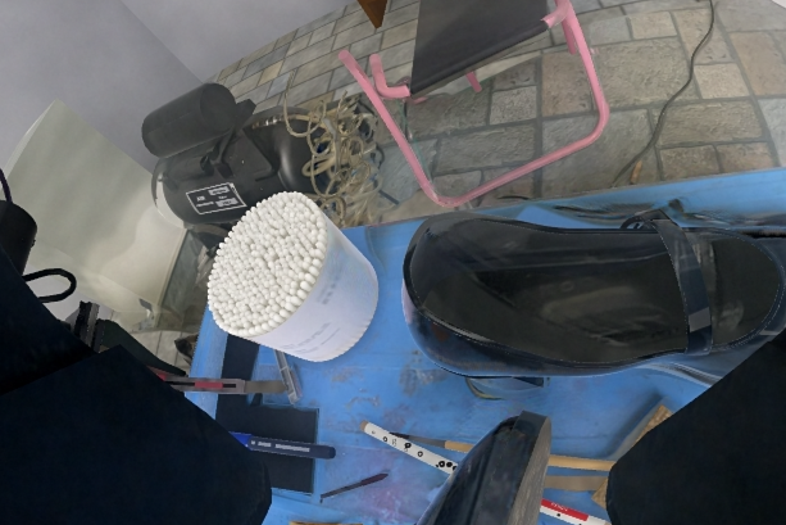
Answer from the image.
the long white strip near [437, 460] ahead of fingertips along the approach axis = 15.1 cm
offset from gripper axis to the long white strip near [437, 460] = 0.3 cm left / 8.7 cm down
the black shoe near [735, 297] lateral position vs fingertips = 15.7 cm right
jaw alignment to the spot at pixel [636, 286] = 10.4 cm right / 1.2 cm up
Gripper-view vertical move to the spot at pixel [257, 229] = Up
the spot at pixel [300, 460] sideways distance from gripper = 9.8 cm left
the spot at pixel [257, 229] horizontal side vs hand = Left
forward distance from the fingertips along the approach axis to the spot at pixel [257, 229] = 20.8 cm
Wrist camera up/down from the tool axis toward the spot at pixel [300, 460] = Down
